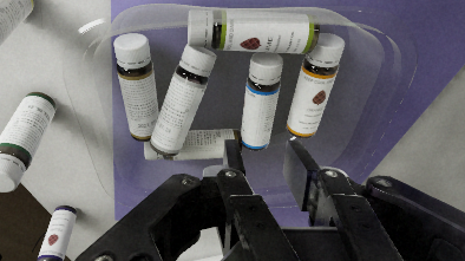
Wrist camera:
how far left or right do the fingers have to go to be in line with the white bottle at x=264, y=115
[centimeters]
1.2 cm to the right

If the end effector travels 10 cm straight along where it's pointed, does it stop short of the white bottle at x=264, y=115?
Nope

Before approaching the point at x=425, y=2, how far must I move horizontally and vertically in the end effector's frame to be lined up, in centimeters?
11.1 cm to the right and 8.0 cm up

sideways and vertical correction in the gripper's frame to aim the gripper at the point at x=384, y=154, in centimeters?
14.2 cm to the right and 5.3 cm down

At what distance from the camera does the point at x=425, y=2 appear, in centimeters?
Around 20.0 cm

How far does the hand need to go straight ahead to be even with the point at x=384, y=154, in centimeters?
Around 11.4 cm

